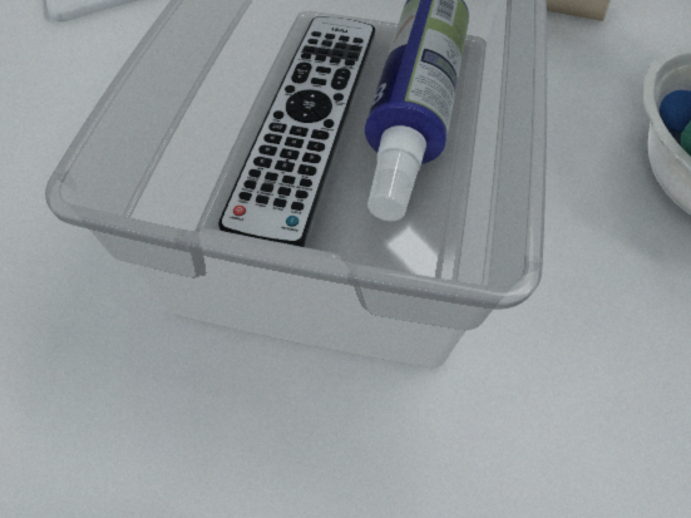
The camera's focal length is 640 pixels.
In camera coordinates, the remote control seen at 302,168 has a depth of 36.9 cm.
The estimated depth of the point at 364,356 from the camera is 33.3 cm.
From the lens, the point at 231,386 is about 32.3 cm away.
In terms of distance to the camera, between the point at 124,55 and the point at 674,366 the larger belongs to the point at 124,55.
